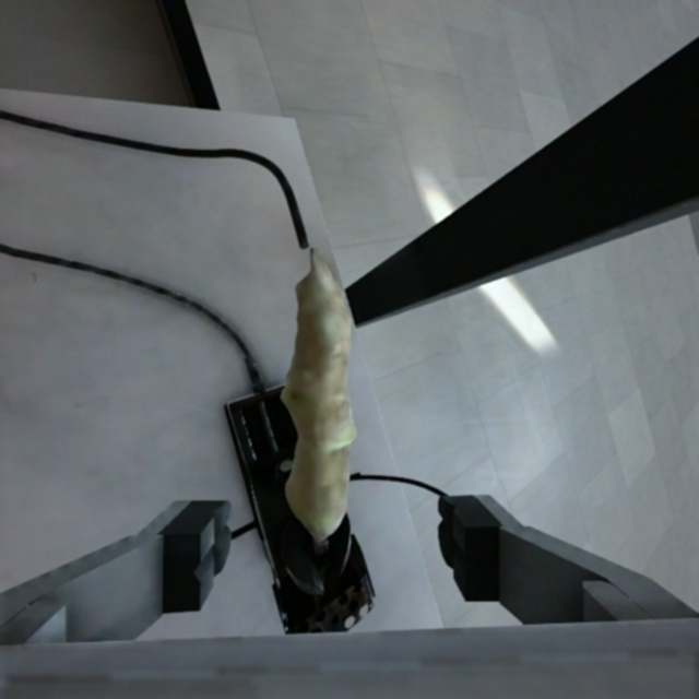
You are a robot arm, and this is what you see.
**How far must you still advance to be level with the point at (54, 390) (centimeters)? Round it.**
Looks like 13 cm.

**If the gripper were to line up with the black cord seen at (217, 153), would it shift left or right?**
Hmm, left.

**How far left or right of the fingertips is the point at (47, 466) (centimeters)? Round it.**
Something like 22 cm to the left.

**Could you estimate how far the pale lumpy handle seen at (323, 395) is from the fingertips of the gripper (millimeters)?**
73 mm in a straight line.

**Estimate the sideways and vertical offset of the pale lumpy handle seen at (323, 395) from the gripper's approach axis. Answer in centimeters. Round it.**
Shift 1 cm to the left and 3 cm up.

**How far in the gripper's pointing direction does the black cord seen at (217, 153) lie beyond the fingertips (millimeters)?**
Close to 120 mm.

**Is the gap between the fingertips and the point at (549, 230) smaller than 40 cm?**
Yes

